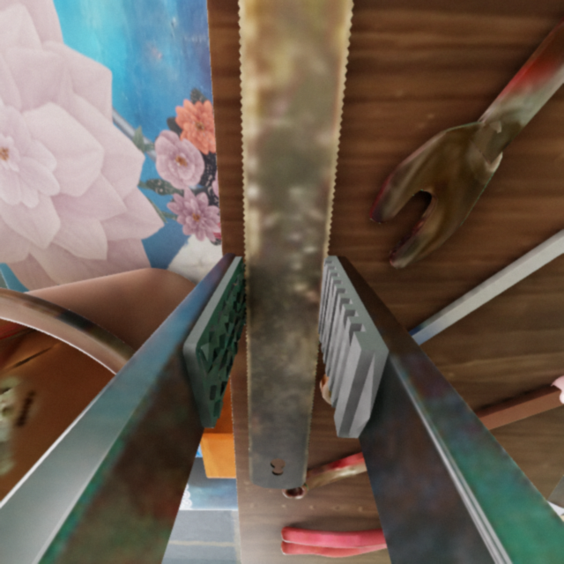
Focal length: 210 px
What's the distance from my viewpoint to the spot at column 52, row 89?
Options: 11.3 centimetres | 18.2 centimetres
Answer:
18.2 centimetres
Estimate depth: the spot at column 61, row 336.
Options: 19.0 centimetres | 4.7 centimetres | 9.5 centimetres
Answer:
9.5 centimetres
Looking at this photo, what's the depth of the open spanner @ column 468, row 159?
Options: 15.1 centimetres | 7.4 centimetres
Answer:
7.4 centimetres
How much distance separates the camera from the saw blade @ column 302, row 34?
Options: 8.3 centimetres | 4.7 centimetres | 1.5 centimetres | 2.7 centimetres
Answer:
4.7 centimetres
